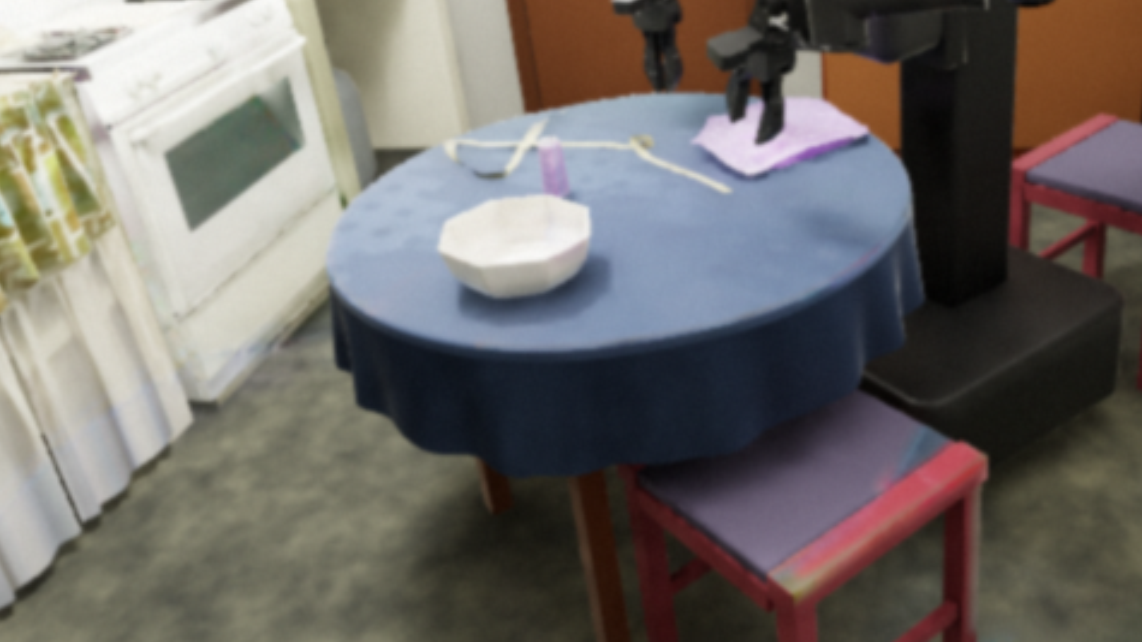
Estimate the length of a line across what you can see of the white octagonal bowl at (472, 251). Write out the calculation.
True span ≈ 21.8 cm
Edges: (440, 254), (588, 240)
Apparent span = √((588 − 440)² + (254 − 240)²) = 149 px
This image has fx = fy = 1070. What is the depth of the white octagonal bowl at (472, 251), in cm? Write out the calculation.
Distance from the camera = focal length × true span / apparent span = 1070 × 21.8 / 149 = 156.6 cm
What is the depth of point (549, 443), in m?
1.516
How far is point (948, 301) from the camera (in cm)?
222.8
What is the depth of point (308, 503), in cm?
238.7
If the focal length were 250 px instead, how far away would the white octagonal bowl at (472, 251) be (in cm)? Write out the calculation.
Distance from the camera = focal length × true span / apparent span = 250 × 21.8 / 149 = 36.6 cm
